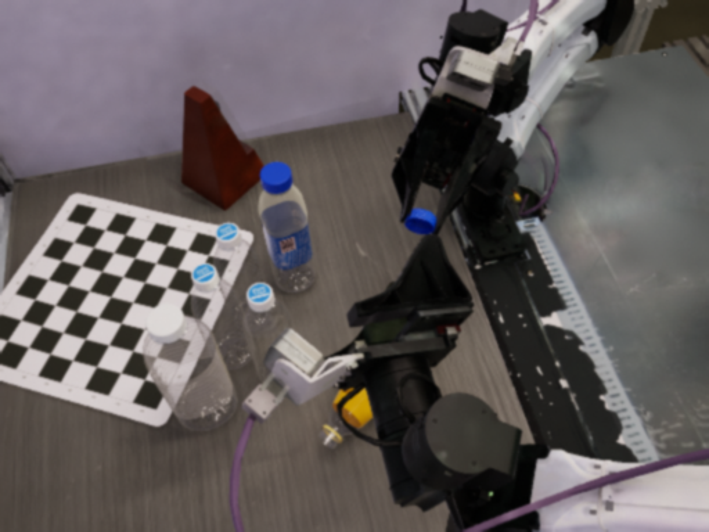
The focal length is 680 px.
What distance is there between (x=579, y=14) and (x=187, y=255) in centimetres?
65.4

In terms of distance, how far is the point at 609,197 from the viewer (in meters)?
1.093

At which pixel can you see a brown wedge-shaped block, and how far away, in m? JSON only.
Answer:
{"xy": [215, 178], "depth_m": 1.071}

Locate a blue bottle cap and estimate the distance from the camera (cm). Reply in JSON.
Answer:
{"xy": [423, 222], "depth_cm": 70.4}

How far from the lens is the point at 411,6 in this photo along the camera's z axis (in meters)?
1.117

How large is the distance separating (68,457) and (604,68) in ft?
3.648

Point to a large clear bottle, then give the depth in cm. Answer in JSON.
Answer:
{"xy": [193, 399], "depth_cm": 81.2}

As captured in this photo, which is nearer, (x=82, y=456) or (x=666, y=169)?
(x=82, y=456)

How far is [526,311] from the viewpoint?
38.58 inches

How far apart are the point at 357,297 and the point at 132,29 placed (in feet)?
1.754

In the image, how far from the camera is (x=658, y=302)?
97.9cm

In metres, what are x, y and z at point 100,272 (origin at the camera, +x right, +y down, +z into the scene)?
(-0.391, 0.010, 1.045)

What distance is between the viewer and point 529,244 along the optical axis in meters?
1.042

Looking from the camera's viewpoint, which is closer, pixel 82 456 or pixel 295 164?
pixel 82 456

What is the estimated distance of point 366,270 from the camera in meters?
1.034

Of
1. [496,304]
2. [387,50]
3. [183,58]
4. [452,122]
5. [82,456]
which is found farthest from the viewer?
[387,50]

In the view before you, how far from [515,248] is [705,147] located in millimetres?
415

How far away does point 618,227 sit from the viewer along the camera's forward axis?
1058 millimetres

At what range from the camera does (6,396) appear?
93.4 cm

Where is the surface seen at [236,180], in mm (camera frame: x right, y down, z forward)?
(-192, -138, 1101)
